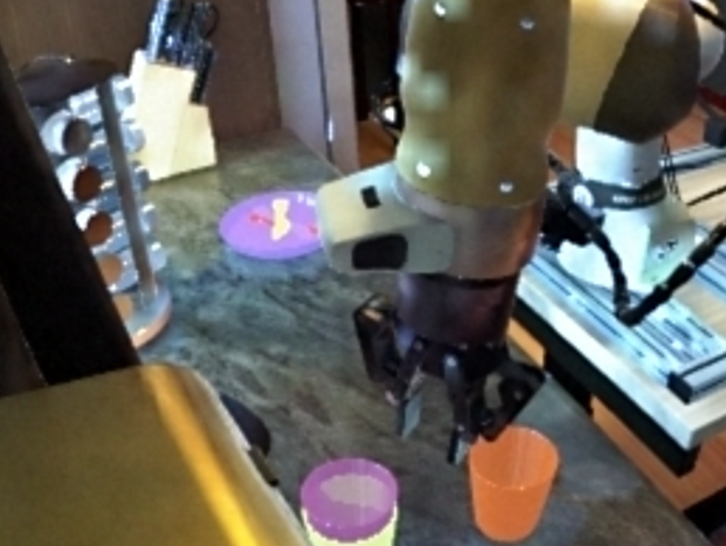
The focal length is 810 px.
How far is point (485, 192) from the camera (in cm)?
40.6
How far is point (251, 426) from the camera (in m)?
0.86
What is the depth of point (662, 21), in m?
0.41
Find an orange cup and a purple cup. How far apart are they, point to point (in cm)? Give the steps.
Orange cup: at (519, 471), depth ≈ 71.7 cm
Purple cup: at (367, 496), depth ≈ 67.7 cm
Offset in the image plane ≈ 14.5 cm
Depth offset = 71.7 - 67.7 = 4.0 cm
Total distance = sqrt(offset in the image plane^2 + depth offset^2) = sqrt(14.5^2 + 4.0^2) = 15.0 cm
